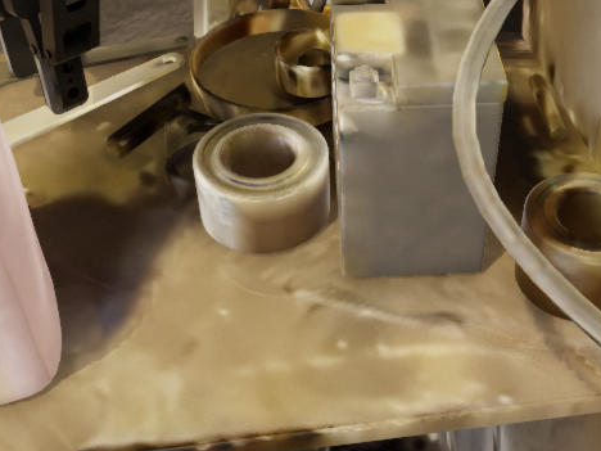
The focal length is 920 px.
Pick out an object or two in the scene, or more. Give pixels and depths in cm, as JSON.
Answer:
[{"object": "grey cable", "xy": [500, 216], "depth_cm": 28.8}]

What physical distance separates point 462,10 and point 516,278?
121 millimetres

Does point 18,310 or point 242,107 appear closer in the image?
point 18,310

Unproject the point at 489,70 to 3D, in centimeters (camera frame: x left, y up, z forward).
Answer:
(-7.3, 6.0, 35.0)

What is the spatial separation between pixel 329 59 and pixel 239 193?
0.484ft

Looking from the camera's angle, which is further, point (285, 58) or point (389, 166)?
point (285, 58)

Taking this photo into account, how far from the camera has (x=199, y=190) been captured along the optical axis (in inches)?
16.88

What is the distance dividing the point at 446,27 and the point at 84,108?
0.23 metres

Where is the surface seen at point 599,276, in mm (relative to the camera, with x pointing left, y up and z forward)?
(-122, -21, 374)

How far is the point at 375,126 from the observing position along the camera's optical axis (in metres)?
0.36

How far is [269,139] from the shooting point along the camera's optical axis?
0.45m

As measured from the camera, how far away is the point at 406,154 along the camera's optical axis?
0.37 m

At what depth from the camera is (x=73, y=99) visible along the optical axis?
484 millimetres

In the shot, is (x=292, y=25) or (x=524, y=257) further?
(x=292, y=25)

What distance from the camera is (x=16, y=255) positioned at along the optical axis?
331 mm

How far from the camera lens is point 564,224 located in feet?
1.34

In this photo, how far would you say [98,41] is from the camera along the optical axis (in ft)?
1.48

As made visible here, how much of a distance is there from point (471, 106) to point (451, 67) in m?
0.07
